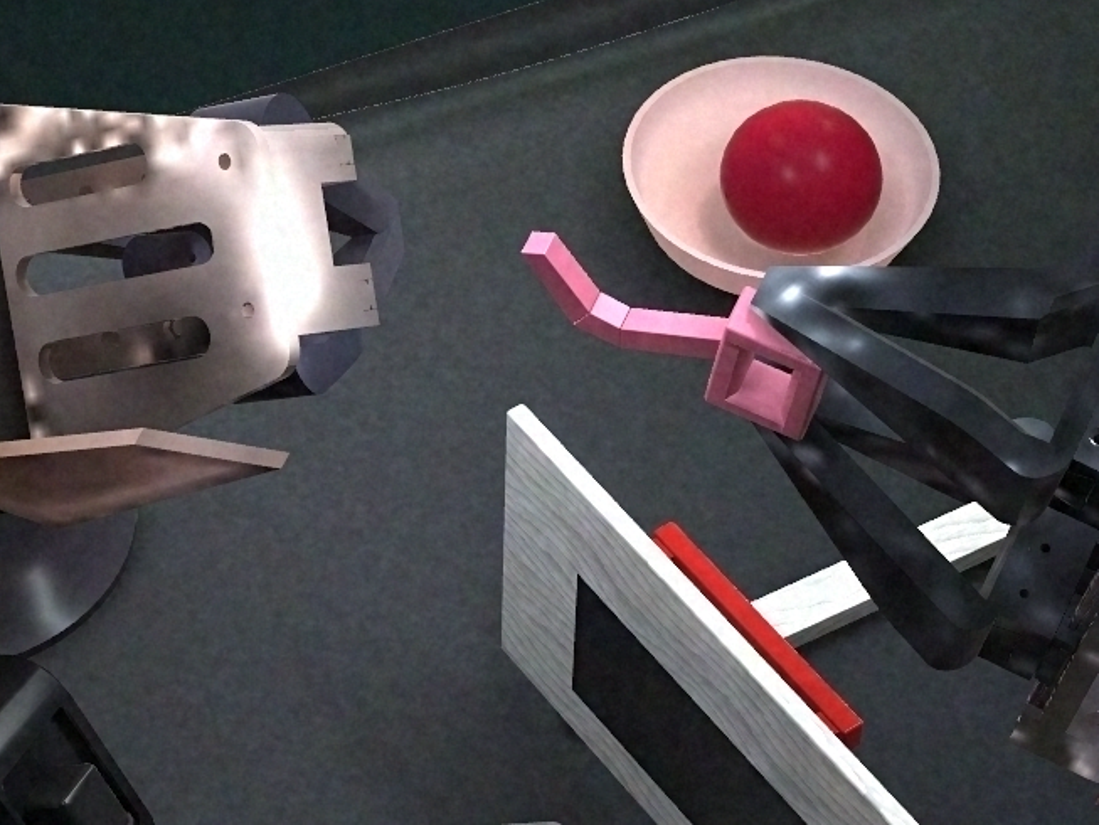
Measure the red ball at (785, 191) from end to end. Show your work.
Physical size ≈ 5.0 cm
Opposite edges: (744, 233), (857, 121)
Size in the image = √((857 - 744)² + (233 - 121)²) = 159 px
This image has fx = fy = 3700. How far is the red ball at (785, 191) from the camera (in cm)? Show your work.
Distance = focal length × physical size / size in the image = 3700 × 5.0 / 159 = 116.4 cm
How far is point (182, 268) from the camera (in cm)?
61.2
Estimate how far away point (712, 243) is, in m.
1.20
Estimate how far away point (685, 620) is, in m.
0.96
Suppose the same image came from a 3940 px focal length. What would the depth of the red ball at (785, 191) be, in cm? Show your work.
Distance = focal length × physical size / size in the image = 3940 × 5.0 / 159 = 123.9 cm
